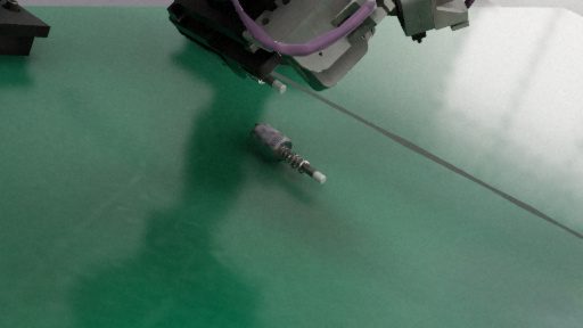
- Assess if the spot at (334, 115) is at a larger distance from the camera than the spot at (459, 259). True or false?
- true
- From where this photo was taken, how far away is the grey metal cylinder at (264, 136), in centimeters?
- 89.0 centimeters
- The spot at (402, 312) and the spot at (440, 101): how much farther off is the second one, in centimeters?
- 62.7 centimeters
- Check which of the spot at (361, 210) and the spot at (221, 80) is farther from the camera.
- the spot at (221, 80)
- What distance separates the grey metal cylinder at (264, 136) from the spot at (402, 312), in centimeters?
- 23.7 centimeters
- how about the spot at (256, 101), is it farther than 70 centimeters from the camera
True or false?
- true
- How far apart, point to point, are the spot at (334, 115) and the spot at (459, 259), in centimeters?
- 29.3 centimeters
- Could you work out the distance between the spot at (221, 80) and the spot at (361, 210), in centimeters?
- 26.1 centimeters
